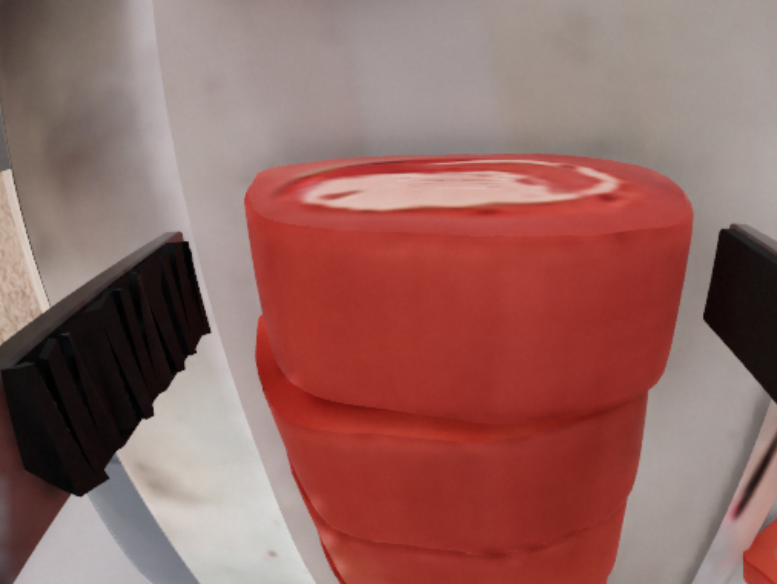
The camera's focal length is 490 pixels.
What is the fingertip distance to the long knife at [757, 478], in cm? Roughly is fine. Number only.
17
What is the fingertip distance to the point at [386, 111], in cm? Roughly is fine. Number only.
6
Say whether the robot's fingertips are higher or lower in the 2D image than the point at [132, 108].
lower
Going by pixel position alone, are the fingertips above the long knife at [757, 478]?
yes
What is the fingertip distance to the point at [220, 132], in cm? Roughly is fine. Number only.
8
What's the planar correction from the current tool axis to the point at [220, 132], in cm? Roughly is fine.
left by 6 and up by 2
